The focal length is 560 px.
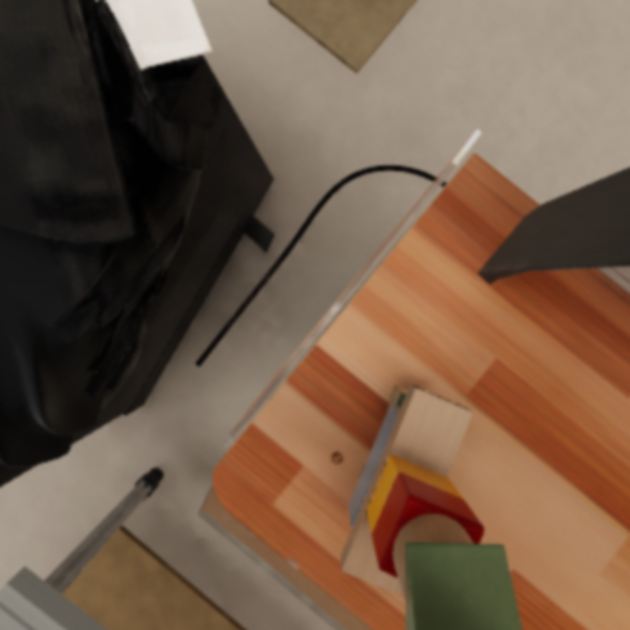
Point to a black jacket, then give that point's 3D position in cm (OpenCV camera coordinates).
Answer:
[40,244], at (-17.4, -4.6, 35.2)

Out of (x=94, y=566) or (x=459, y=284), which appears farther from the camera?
(x=94, y=566)

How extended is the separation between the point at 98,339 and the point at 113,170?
0.139m

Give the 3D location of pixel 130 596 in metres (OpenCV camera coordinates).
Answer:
(-0.229, 0.346, 0.714)

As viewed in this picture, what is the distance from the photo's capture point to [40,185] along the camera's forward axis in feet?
1.095

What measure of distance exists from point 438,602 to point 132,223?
267 mm

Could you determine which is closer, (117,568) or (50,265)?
(50,265)

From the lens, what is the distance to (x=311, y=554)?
338 mm

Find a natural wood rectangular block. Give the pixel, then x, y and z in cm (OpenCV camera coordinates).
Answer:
(423, 427), at (5.0, 5.1, 26.2)

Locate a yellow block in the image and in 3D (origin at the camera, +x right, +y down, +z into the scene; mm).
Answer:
(393,465), at (34, 64, 248)

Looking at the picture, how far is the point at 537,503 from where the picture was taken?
1.104 feet

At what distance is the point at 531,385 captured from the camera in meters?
0.334

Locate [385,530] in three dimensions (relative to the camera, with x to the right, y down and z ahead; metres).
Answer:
(0.026, 0.080, 0.216)

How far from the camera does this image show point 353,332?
1.095ft

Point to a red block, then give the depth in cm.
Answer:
[415, 501], 20.3 cm

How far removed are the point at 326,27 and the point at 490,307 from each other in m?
0.677

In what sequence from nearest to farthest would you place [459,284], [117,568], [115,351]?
[459,284], [115,351], [117,568]

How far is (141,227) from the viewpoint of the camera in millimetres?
369

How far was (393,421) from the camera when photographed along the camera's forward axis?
0.923 feet

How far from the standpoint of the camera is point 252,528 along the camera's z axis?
338 millimetres

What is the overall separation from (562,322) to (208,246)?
0.469m
